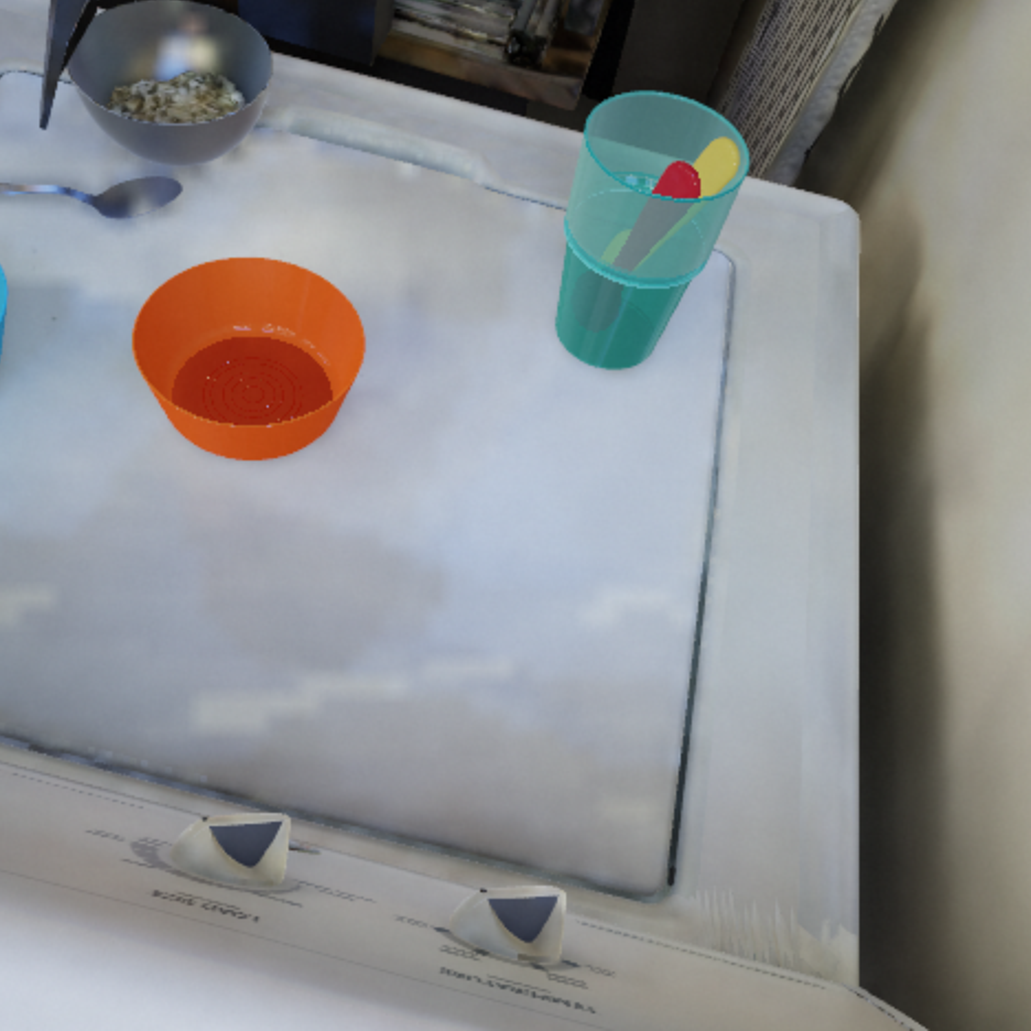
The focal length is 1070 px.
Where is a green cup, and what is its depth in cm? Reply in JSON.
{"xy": [626, 245], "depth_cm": 55.2}
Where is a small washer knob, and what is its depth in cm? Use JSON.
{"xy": [516, 917], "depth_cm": 34.5}
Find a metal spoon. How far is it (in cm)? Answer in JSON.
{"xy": [135, 192], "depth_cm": 66.1}
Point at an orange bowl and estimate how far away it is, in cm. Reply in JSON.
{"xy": [285, 333], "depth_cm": 62.1}
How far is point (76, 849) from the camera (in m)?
0.327
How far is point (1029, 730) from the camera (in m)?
0.486
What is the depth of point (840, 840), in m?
0.493
